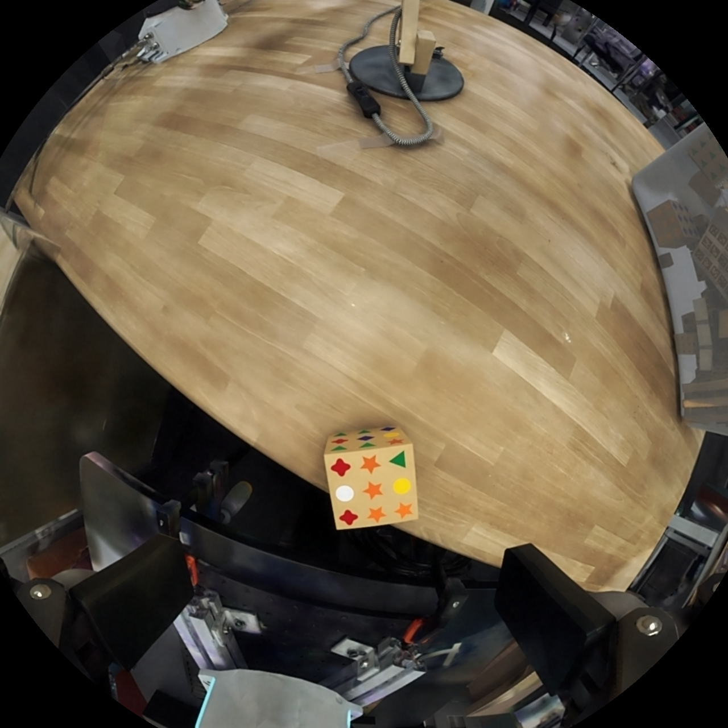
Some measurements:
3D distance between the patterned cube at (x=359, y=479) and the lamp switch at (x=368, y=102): 0.347 meters.
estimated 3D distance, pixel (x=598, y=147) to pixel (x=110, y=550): 0.891 meters.
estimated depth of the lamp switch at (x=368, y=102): 0.213 meters.
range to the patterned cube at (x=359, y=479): 0.173 meters.
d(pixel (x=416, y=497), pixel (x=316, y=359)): 0.128 meters.
